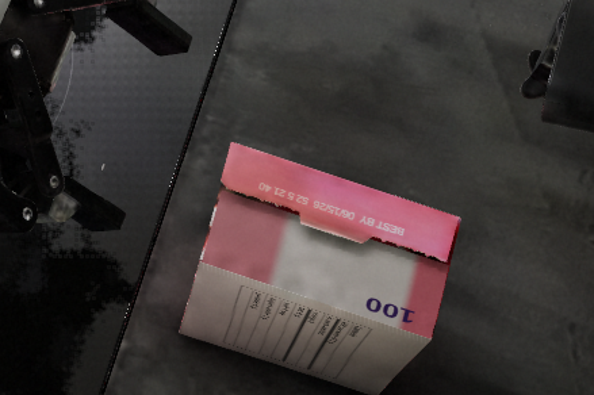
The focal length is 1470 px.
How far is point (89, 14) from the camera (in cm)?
93.2
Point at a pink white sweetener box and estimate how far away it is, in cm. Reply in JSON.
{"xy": [337, 311], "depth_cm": 73.3}
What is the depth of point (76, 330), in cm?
85.6
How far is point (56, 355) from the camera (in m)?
0.849
